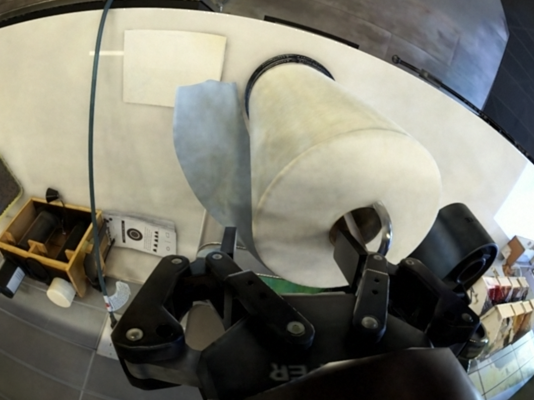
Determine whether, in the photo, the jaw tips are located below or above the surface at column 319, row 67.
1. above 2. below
2.
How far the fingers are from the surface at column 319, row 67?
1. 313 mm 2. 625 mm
1.
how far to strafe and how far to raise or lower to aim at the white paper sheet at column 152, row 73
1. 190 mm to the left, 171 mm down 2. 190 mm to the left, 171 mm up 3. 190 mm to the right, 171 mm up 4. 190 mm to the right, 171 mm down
2.
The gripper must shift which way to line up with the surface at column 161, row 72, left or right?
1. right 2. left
2.
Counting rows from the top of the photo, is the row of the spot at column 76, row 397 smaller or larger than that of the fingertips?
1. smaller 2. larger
2.
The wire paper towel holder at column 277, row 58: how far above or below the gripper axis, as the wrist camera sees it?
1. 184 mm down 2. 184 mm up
2.
